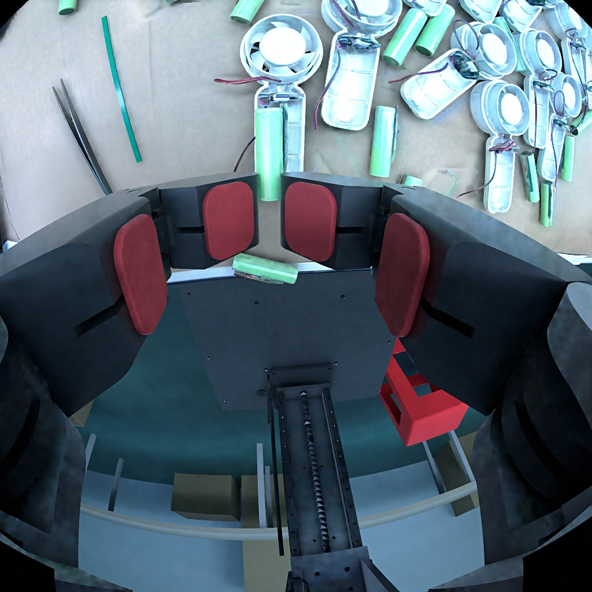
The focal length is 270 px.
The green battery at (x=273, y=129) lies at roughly 11.5 centimetres from the camera.
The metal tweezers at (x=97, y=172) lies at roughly 14.7 centimetres from the camera.
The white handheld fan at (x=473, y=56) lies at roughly 10.7 centimetres from the camera.
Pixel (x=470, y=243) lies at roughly 4.8 centimetres from the camera.
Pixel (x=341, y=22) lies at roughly 10.1 centimetres from the camera.
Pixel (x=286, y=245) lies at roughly 13.9 centimetres from the camera.
